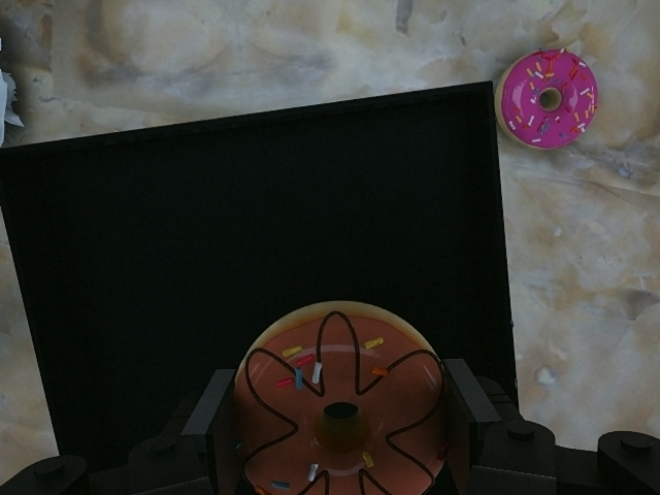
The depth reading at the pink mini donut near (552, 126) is 32 centimeters.
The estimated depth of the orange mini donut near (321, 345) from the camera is 13 centimeters.
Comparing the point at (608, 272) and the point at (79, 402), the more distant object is the point at (608, 272).
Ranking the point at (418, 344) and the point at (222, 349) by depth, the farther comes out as the point at (222, 349).
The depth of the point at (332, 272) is 21 centimeters.
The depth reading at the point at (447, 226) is 20 centimeters.
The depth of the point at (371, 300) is 21 centimeters.
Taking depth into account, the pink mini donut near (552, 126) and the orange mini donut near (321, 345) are 24 centimeters apart.
